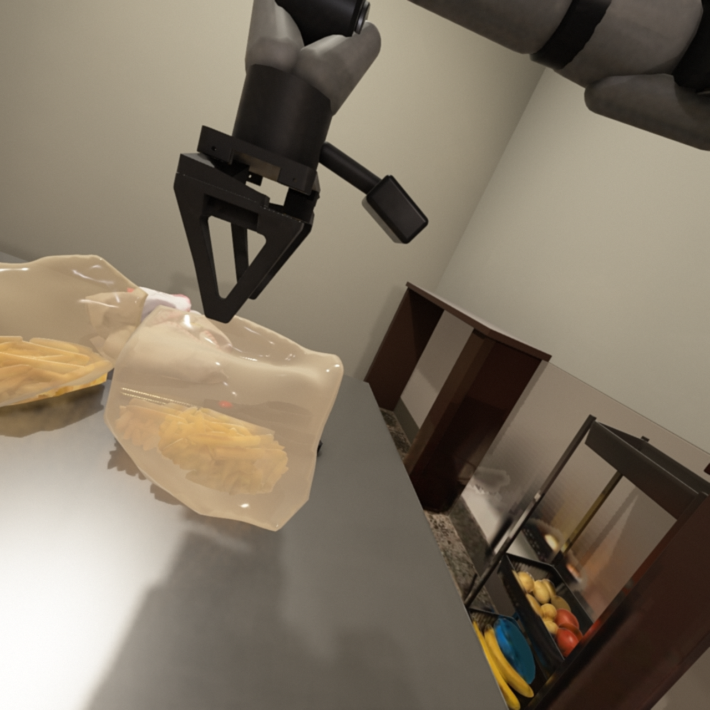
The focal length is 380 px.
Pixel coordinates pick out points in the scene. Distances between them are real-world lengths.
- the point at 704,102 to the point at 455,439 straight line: 1.73m
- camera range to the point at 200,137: 0.20m
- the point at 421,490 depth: 1.94m
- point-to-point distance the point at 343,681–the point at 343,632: 0.03m
